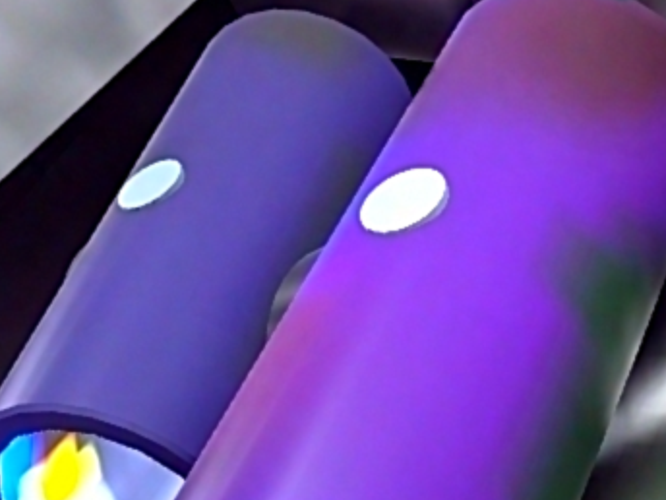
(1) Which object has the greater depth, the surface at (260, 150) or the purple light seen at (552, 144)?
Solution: the surface at (260, 150)
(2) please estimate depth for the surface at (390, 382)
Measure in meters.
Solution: approx. 0.145 metres
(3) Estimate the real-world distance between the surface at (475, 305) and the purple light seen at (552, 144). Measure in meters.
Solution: approx. 0.028 metres
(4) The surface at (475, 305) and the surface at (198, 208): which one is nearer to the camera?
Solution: the surface at (475, 305)
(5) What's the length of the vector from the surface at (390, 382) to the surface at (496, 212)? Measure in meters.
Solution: approx. 0.028 metres
